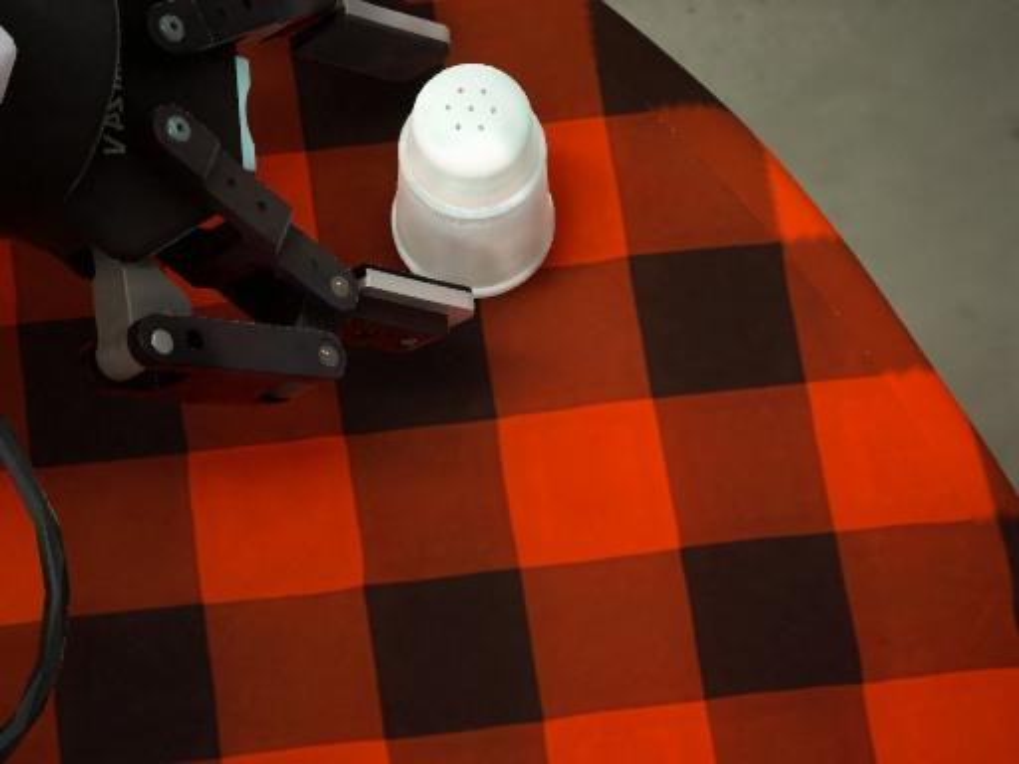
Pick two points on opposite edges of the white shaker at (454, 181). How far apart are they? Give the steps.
Physical size ~ 3.7 cm
Edge pixels: (398, 181), (547, 181)
Apparent size = 547 - 398 = 149 px
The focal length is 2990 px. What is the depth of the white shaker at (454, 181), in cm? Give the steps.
Distance from the camera = focal length * physical size / apparent size = 2990 * 3.7 / 149 = 74.2 cm
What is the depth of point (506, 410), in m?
0.774
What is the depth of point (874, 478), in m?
0.768
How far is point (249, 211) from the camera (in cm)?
68.6
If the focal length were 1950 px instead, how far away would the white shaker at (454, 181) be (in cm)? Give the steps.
Distance from the camera = focal length * physical size / apparent size = 1950 * 3.7 / 149 = 48.4 cm
